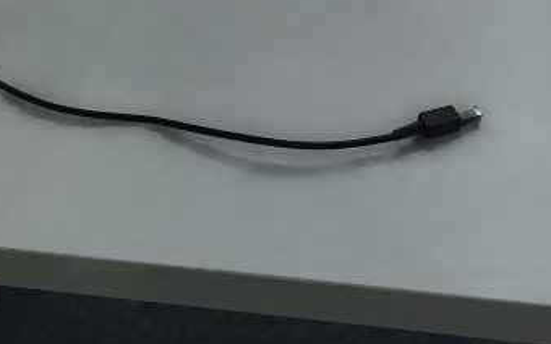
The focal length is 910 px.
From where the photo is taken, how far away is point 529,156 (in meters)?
0.440

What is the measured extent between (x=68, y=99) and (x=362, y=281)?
0.629 feet

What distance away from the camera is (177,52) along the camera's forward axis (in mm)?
503

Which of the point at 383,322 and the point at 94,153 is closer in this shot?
the point at 383,322

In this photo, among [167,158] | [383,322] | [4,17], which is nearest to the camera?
[383,322]

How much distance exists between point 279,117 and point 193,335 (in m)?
0.811

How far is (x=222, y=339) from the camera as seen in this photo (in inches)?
48.11

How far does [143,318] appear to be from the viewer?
1.251 meters

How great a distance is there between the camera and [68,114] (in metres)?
0.476

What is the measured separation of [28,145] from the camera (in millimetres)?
464

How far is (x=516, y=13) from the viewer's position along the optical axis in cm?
50.7

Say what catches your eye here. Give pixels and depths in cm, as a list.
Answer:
- black cable [435,125]: 44.3 cm

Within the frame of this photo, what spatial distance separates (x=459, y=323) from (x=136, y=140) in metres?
0.183

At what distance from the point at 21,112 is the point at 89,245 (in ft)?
0.330

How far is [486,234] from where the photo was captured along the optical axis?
411mm

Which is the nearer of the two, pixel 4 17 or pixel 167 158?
pixel 167 158

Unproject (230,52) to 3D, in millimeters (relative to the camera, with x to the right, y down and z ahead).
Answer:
(-24, -65, 500)

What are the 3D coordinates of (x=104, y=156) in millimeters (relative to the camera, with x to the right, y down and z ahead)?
(-86, -8, 456)
